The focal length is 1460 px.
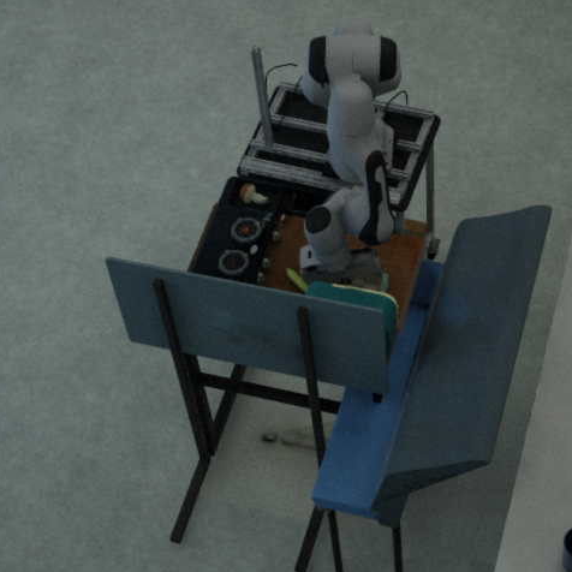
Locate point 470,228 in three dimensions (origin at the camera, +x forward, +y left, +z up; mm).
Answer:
(3817, -481, 149)

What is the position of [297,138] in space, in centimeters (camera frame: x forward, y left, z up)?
(414.7, -3.3, 41.9)

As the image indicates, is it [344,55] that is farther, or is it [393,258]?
[393,258]

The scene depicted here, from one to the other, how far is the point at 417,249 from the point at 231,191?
0.53m

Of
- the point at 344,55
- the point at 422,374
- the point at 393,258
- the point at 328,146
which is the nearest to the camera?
the point at 344,55

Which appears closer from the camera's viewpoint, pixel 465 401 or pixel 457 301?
pixel 465 401

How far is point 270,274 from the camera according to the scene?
3.83 meters

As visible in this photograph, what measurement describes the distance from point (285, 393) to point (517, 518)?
848 mm

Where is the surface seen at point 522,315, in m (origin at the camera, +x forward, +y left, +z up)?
(3.482, -0.561, -0.070)

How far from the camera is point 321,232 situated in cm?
349.7

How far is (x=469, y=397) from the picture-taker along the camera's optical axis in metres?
3.42

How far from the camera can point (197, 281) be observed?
3.55 metres

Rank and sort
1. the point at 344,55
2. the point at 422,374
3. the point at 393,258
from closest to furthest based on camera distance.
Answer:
the point at 344,55 → the point at 422,374 → the point at 393,258

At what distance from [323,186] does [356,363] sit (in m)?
0.59

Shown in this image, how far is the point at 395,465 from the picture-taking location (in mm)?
3445

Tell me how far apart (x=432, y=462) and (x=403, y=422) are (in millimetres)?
180

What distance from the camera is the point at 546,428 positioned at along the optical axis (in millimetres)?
3457

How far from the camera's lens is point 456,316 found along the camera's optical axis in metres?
3.64

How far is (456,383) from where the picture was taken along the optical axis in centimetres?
348.4

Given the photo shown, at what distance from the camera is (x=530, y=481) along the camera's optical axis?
3380mm

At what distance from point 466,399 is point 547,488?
0.889ft

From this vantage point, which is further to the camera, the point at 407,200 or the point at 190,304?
the point at 407,200

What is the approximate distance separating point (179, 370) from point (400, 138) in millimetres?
910
